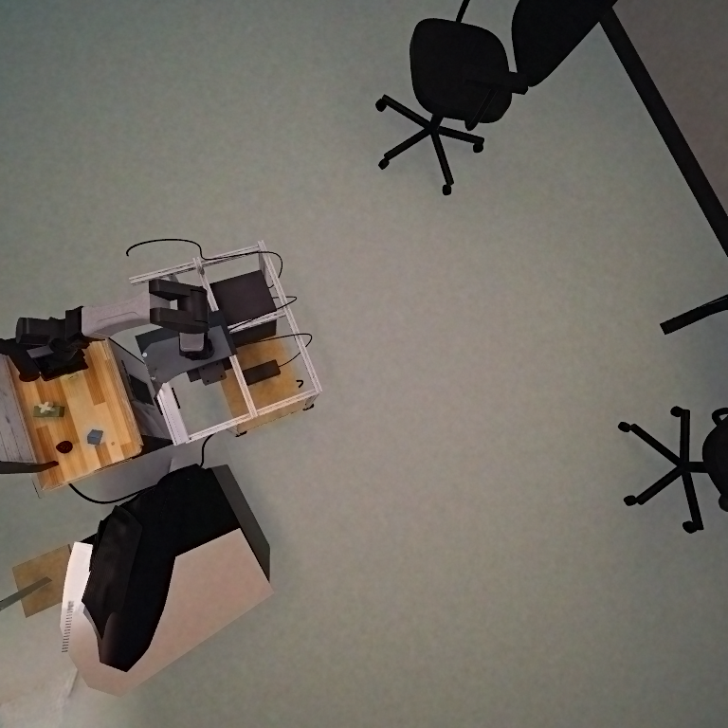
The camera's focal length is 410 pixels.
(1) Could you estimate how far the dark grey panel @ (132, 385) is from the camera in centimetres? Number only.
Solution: 130.2
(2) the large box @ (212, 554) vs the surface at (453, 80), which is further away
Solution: surface at (453, 80)
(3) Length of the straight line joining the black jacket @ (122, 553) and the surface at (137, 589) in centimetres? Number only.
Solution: 10.4
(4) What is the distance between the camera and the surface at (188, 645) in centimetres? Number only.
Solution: 111.2
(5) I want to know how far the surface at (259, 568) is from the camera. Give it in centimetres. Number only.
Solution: 119.0
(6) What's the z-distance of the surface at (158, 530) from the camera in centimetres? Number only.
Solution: 113.2
